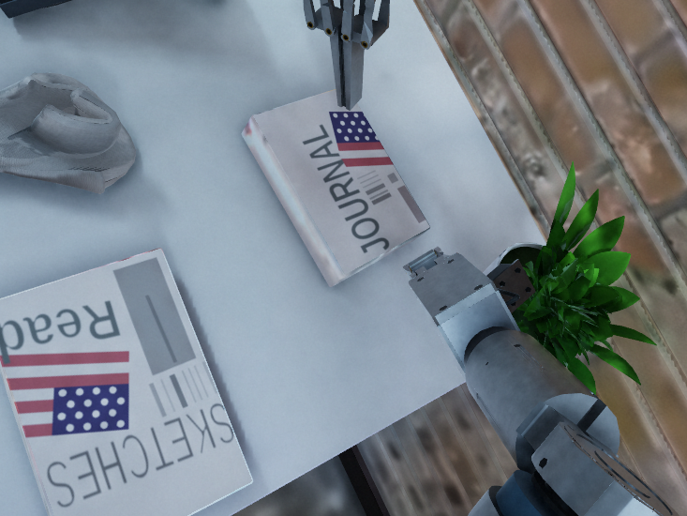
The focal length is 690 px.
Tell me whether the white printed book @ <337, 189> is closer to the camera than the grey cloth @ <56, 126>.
Nope
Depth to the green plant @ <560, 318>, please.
Approx. 56.9 cm
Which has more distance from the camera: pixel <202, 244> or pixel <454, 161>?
Pixel <454, 161>
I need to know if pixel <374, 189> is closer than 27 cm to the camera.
Nope
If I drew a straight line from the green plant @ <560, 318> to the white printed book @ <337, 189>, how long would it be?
Approx. 23.0 cm
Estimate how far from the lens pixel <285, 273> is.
Approx. 63.0 cm
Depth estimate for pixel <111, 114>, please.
Approx. 53.7 cm
